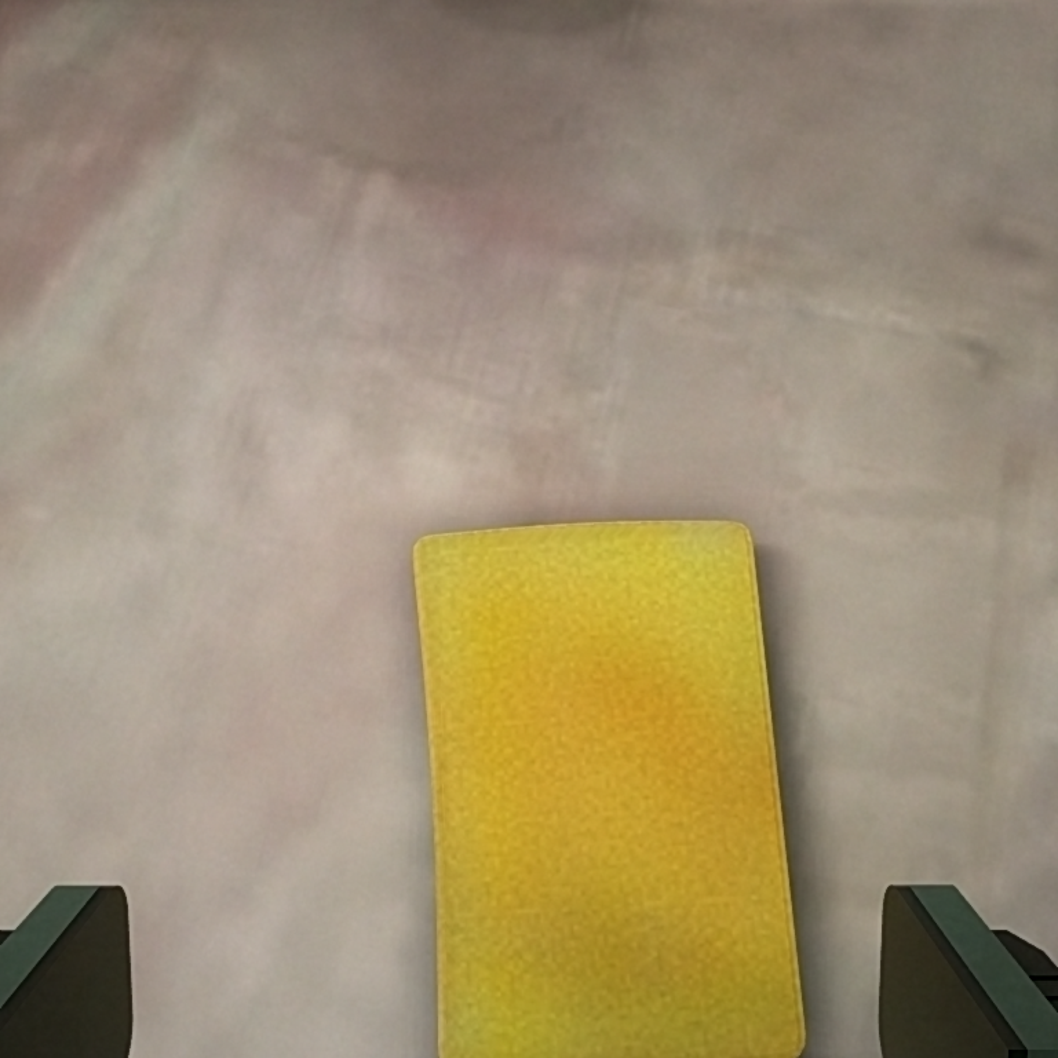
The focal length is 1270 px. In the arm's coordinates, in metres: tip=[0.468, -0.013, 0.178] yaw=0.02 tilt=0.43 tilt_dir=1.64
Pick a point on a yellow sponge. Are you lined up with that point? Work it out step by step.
Yellow sponge: pixel (638, 729)
Where the gripper would land: (526, 933)
Gap right in the image ~ 0.022 m
Gap up in the image ~ 0.039 m
Image right, in the arm's axes = (cos(yaw), sin(yaw)) = (cos(0.02), sin(0.02)) = (1.000, 0.020)
Image up, in the arm's axes = (-sin(yaw), cos(yaw)) = (-0.020, 1.000)
Move = gap right * image right + gap up * image up = 0.022 * (1.000, 0.020) + 0.039 * (-0.020, 1.000) = (0.021, 0.039) m
New position = tip + move = (0.468, -0.013) + (0.021, 0.039) = (0.489, 0.026) m
Length of the move = sqrt(0.021**2 + 0.039**2) = 0.044 m
Lined up (within 0.02 m)? 0.044 >= 0.02, so no
